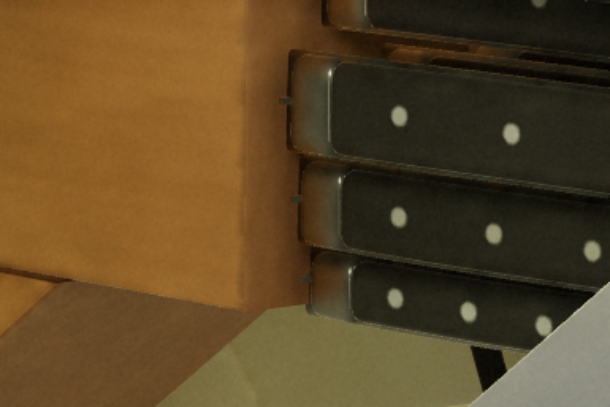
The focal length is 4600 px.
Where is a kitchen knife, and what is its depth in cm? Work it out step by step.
Location: (572, 135)
Edge pixels: (440, 174), (455, 68)
Apparent span = √((455 − 440)² + (174 − 68)²) = 107 px
Physical span ≈ 2.5 cm
Distance = focal length × physical span ÷ apparent span = 4600 × 2.5 ÷ 107 = 107.5 cm
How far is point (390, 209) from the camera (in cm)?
107.2
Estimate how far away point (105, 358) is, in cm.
119.6
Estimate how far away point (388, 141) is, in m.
1.06
